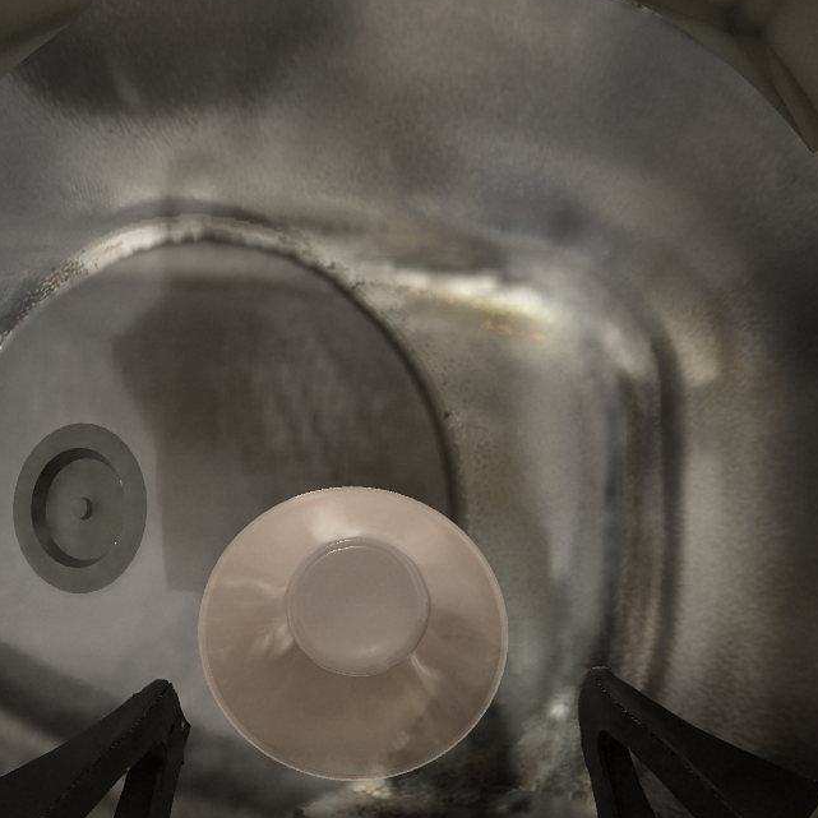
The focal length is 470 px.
Prompt: Please state the horizontal and vertical adjustment that aligns the gripper's axis with point (460, 377). Answer in mm.
Response: Right: 39 mm, up: 39 mm.

Prompt: Would the tool's pointing direction hit within 20 mm of the translucent round container at pixel (398, 656)? Write 1 for yes and 0 for no.
Response: 0

Prompt: how far ahead along the gripper direction is the translucent round container at pixel (398, 656)
Answer in mm.
Response: Roughly 66 mm.

Prompt: Point (106, 70) — how much sideways and how much up or down to line up in mm?
Response: Left: 109 mm, up: 178 mm.

Prompt: State whether point (574, 143) appears left or right of the gripper.
Response: Right.

Prompt: How far forward is point (106, 70), measured from the fingertips along where the gripper points in mm?
Response: Roughly 105 mm.

